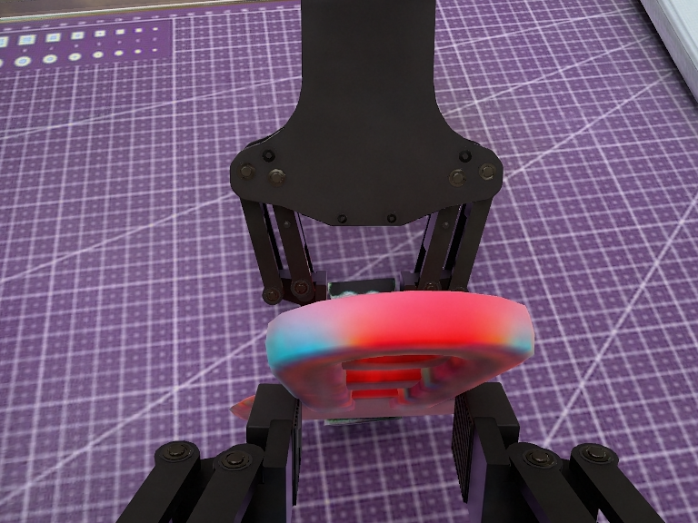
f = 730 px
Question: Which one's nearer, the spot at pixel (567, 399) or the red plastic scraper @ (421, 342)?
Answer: the red plastic scraper @ (421, 342)

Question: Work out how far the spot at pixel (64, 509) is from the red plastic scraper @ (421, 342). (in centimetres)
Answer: 20.2 cm

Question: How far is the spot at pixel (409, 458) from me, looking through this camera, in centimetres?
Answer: 25.3 cm

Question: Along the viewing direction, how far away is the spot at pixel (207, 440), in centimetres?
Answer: 25.7 cm

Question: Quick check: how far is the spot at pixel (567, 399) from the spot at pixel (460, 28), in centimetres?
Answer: 22.5 cm

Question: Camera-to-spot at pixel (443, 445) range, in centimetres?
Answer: 25.6 cm

